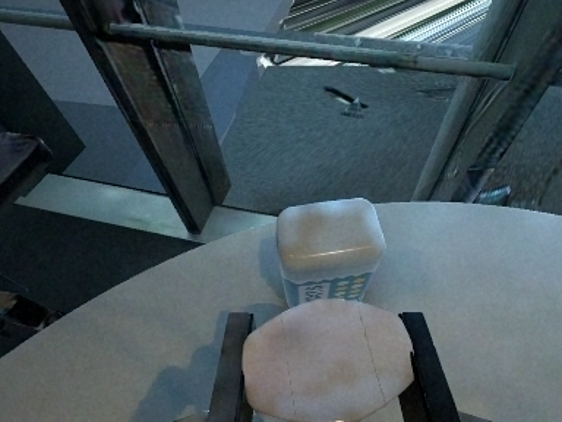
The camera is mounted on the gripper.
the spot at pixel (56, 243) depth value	160.2 cm
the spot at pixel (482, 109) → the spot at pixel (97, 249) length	162.1 cm
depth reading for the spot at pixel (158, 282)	26.7 cm
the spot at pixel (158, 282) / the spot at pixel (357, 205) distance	17.6 cm
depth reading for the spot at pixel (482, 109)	79.2 cm
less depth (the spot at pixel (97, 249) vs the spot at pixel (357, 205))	The spot at pixel (357, 205)
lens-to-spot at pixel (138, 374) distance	22.7 cm
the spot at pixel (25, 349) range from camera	24.3 cm
